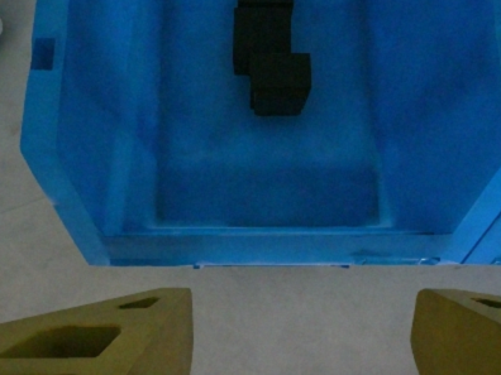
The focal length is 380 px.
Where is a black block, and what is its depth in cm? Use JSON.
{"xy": [290, 71], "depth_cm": 19.7}
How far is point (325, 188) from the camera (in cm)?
21.7
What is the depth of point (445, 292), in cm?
6.3
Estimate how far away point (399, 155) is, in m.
0.186
